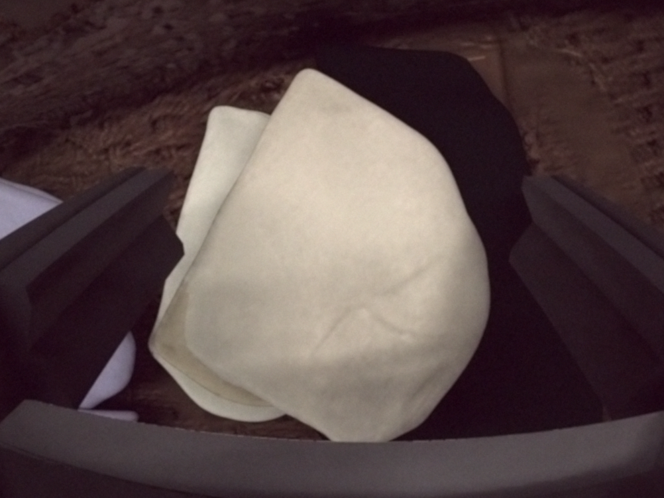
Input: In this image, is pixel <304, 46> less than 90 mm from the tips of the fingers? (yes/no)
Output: Yes
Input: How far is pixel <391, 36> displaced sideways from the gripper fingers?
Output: 14 mm right
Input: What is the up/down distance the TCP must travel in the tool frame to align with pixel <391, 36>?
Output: 42 mm up
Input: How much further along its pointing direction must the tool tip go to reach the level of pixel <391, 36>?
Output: Around 43 mm
